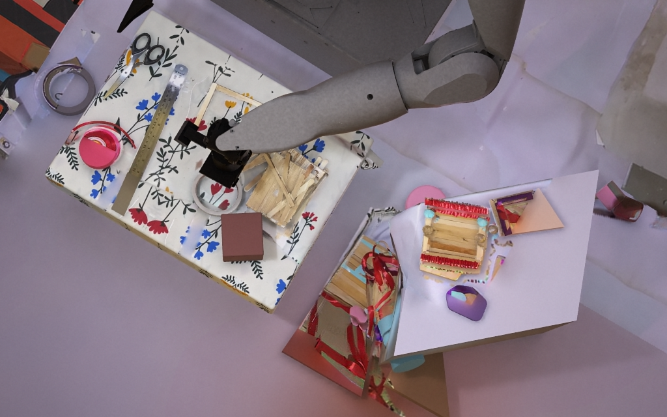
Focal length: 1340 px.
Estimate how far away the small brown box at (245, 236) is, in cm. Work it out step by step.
Physical span ≈ 7.8 cm
Edge pixels: (222, 238), (263, 236)
Apparent span = √((263 - 222)² + (238 - 236)²) = 41 px
Depth = focal length · physical span / apparent span = 1340 · 7.8 / 41 = 254.9 cm
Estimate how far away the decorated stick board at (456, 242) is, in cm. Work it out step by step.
Physical span ≈ 15.1 cm
Edge pixels: (451, 280), (463, 202)
Apparent span = √((463 - 451)² + (280 - 202)²) = 79 px
Depth = focal length · physical span / apparent span = 1340 · 15.1 / 79 = 256.1 cm
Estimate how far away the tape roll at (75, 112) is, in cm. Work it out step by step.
Physical span ≈ 11.1 cm
Edge pixels: (54, 110), (82, 67)
Apparent span = √((82 - 54)² + (110 - 67)²) = 51 px
Depth = focal length · physical span / apparent span = 1340 · 11.1 / 51 = 291.6 cm
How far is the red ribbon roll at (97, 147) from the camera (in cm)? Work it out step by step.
Physical span ≈ 7.5 cm
Edge pixels: (89, 132), (107, 167)
Apparent span = √((107 - 89)² + (167 - 132)²) = 39 px
Depth = focal length · physical span / apparent span = 1340 · 7.5 / 39 = 257.7 cm
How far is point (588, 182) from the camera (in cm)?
263.6
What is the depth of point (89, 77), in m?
2.855
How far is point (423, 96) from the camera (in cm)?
226.1
